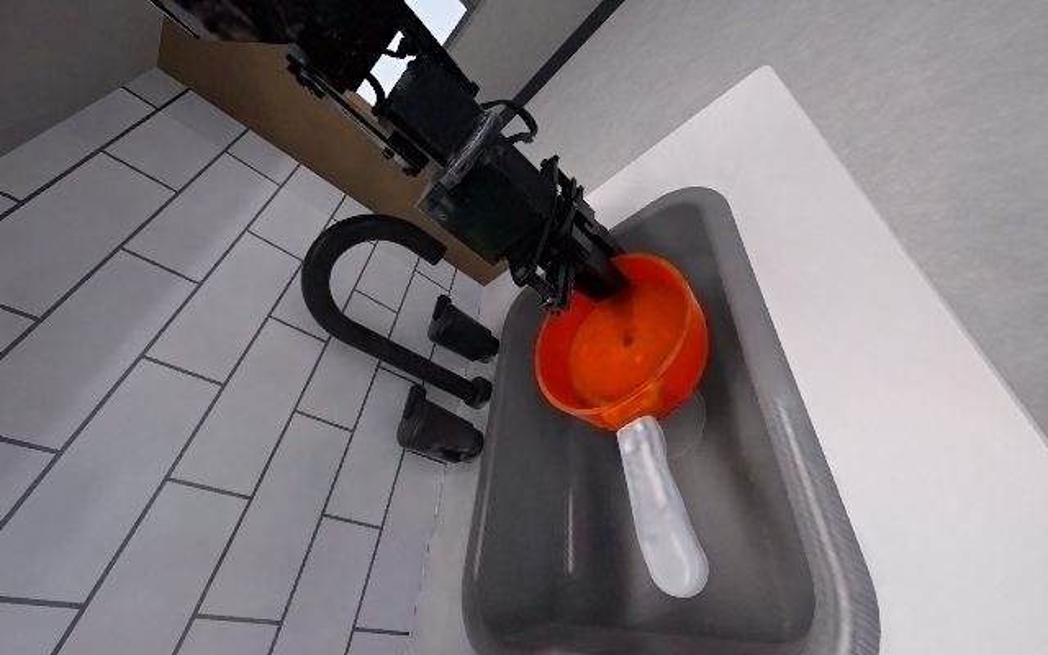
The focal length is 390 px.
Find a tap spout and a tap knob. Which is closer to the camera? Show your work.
Tap spout: pixel (329, 243), depth ≈ 21.1 cm
Tap knob: pixel (451, 331), depth ≈ 28.1 cm
Depths: 21.1 < 28.1
Closer to the camera: tap spout
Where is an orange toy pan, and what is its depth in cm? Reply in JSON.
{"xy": [662, 346], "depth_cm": 19.1}
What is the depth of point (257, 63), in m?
0.25
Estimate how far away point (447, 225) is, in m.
0.19
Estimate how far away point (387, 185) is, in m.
0.31
